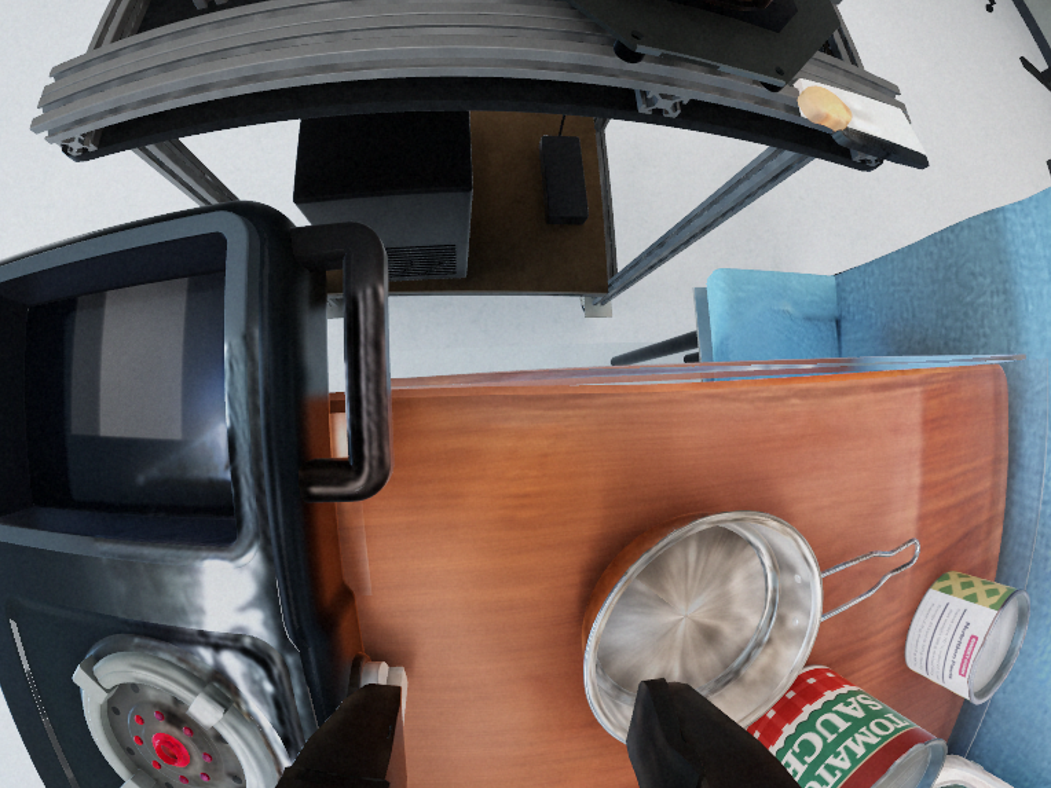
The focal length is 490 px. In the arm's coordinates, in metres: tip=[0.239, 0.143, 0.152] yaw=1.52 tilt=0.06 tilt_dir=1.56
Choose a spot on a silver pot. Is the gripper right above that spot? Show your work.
Silver pot: pixel (696, 597)
Going straight down, the gripper lands at: (497, 611)
Error right in the picture ≈ 0.079 m
Error up in the picture ≈ -0.001 m
Picture right, in the arm's axes = (cos(yaw), sin(yaw)) = (cos(1.52), sin(1.52)) = (0.051, 0.999)
Picture up, in the arm's axes = (-sin(yaw), cos(yaw)) = (-0.999, 0.051)
Move = error right × picture right + error up × picture up = 0.079 × (0.051, 0.999) + (-0.001) × (-0.999, 0.051) = (0.005, 0.079) m
New position = tip + move = (0.239, 0.143) + (0.005, 0.079) = (0.244, 0.222) m
Distance to move = √(0.005² + 0.079²) = 0.079 m
Lined up (within 0.02 m)? 0.079 ≥ 0.02, so no
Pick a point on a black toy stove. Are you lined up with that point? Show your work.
Black toy stove: pixel (198, 575)
Going straight down, the gripper lands at: (497, 611)
Error right in the picture ≈ -0.091 m
Error up in the picture ≈ 0.024 m
Picture right, in the arm's axes = (cos(yaw), sin(yaw)) = (cos(1.52), sin(1.52)) = (0.051, 0.999)
Picture up, in the arm's axes = (-sin(yaw), cos(yaw)) = (-0.999, 0.051)
Move = error right × picture right + error up × picture up = -0.091 × (0.051, 0.999) + 0.024 × (-0.999, 0.051) = (-0.029, -0.090) m
New position = tip + move = (0.239, 0.143) + (-0.029, -0.090) = (0.210, 0.053) m
Distance to move = √((-0.029)² + (-0.090)²) = 0.095 m
Lined up (within 0.02 m)? 0.095 ≥ 0.02, so no
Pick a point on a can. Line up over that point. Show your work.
Can: pixel (970, 651)
Going straight down, the gripper lands at: (497, 611)
Error right in the picture ≈ 0.232 m
Error up in the picture ≈ -0.048 m
Picture right, in the arm's axes = (cos(yaw), sin(yaw)) = (cos(1.52), sin(1.52)) = (0.051, 0.999)
Picture up, in the arm's axes = (-sin(yaw), cos(yaw)) = (-0.999, 0.051)
Move = error right × picture right + error up × picture up = 0.232 × (0.051, 0.999) + (-0.048) × (-0.999, 0.051) = (0.060, 0.229) m
New position = tip + move = (0.239, 0.143) + (0.060, 0.229) = (0.299, 0.372) m
Distance to move = √(0.060² + 0.229²) = 0.237 m
Lined up already (within 0.02 m)? 0.237 ≥ 0.02, so no
